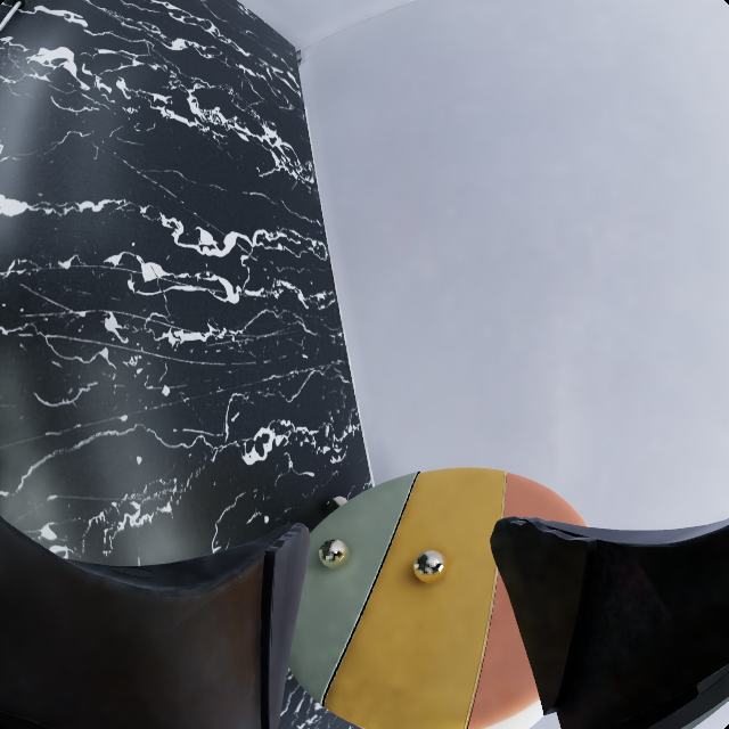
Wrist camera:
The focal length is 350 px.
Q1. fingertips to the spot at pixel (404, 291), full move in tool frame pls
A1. right: 36 mm, then down: 20 mm, then forward: 347 mm

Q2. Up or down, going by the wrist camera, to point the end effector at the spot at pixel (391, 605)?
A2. down

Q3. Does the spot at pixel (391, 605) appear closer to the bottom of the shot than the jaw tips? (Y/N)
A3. Y

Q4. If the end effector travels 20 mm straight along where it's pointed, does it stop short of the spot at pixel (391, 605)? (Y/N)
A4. Y

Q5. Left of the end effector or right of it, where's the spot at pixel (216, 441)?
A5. left

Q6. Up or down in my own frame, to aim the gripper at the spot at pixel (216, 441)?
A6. down

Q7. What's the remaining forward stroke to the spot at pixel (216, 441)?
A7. 116 mm

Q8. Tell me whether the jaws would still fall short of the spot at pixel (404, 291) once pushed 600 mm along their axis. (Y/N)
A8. N

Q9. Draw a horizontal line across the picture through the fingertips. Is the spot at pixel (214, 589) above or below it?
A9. below

